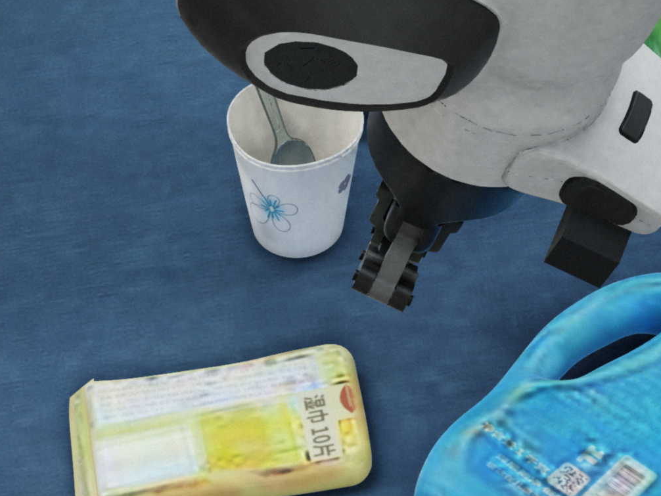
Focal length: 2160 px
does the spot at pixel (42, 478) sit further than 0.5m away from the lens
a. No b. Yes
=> b
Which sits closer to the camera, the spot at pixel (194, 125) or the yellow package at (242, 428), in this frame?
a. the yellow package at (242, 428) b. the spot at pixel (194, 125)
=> a
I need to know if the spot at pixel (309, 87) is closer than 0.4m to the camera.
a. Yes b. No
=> b
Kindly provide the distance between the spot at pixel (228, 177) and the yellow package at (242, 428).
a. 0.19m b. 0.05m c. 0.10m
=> a
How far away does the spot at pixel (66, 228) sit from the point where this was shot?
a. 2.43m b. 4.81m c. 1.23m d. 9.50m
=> c
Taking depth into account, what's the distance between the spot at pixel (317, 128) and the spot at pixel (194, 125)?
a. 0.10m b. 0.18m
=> a
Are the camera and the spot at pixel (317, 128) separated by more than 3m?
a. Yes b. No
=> b
